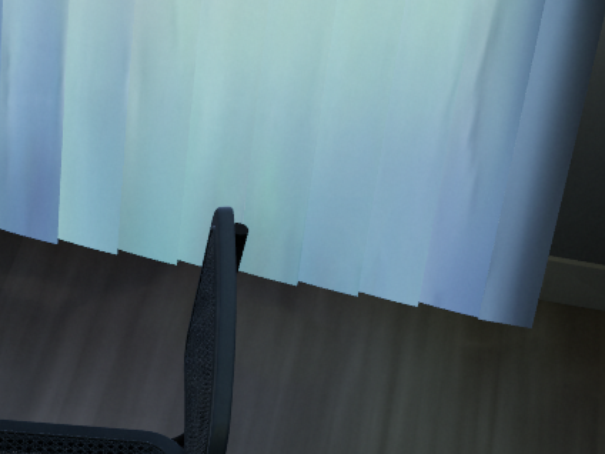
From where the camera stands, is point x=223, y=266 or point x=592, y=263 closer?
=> Point x=223, y=266, it seems.
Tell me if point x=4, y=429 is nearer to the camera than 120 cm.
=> nope
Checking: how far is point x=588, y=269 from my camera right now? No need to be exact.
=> Looks like 369 cm.
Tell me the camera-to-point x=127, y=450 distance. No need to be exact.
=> Estimated at 267 cm.
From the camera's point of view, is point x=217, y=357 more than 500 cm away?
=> nope
